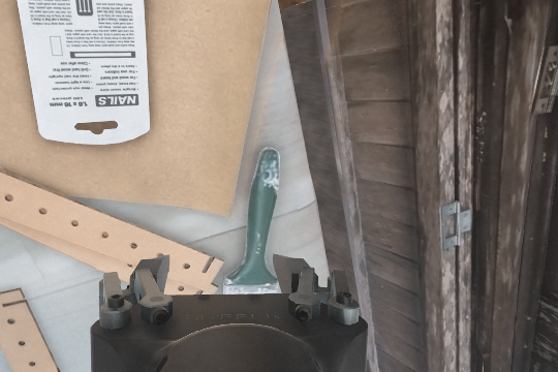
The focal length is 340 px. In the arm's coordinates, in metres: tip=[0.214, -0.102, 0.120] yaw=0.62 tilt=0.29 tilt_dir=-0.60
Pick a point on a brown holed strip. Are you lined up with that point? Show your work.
Brown holed strip: pixel (90, 225)
Going straight down, the gripper lands at: (211, 220)
Error right in the image ≈ -0.095 m
Error up in the image ≈ 0.004 m
Image right, in the arm's axes = (cos(yaw), sin(yaw)) = (cos(0.62), sin(0.62)) = (0.814, 0.581)
Image up, in the arm's axes = (-sin(yaw), cos(yaw)) = (-0.581, 0.814)
Move = error right × image right + error up × image up = -0.095 × (0.814, 0.581) + 0.004 × (-0.581, 0.814) = (-0.080, -0.052) m
New position = tip + move = (0.214, -0.102) + (-0.080, -0.052) = (0.134, -0.154) m
Length of the move = √((-0.080)² + (-0.052)²) = 0.095 m
Lined up (within 0.02 m)? 0.095 ≥ 0.02, so no
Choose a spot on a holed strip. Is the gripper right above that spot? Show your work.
Holed strip: pixel (20, 329)
Going straight down, the gripper lands at: (211, 220)
Error right in the image ≈ -0.161 m
Error up in the image ≈ -0.091 m
Image right, in the arm's axes = (cos(yaw), sin(yaw)) = (cos(0.62), sin(0.62)) = (0.814, 0.581)
Image up, in the arm's axes = (-sin(yaw), cos(yaw)) = (-0.581, 0.814)
Move = error right × image right + error up × image up = -0.161 × (0.814, 0.581) + (-0.091) × (-0.581, 0.814) = (-0.078, -0.168) m
New position = tip + move = (0.214, -0.102) + (-0.078, -0.168) = (0.136, -0.270) m
Length of the move = √((-0.078)² + (-0.168)²) = 0.185 m
Lined up (within 0.02 m)? 0.185 ≥ 0.02, so no
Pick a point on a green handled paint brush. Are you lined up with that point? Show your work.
Green handled paint brush: pixel (248, 282)
Going straight down, the gripper lands at: (211, 220)
Error right in the image ≈ 0.032 m
Error up in the image ≈ -0.056 m
Image right, in the arm's axes = (cos(yaw), sin(yaw)) = (cos(0.62), sin(0.62)) = (0.814, 0.581)
Image up, in the arm's axes = (-sin(yaw), cos(yaw)) = (-0.581, 0.814)
Move = error right × image right + error up × image up = 0.032 × (0.814, 0.581) + (-0.056) × (-0.581, 0.814) = (0.059, -0.027) m
New position = tip + move = (0.214, -0.102) + (0.059, -0.027) = (0.273, -0.129) m
Length of the move = √(0.059² + (-0.027)²) = 0.065 m
Lined up (within 0.02 m)? 0.065 ≥ 0.02, so no
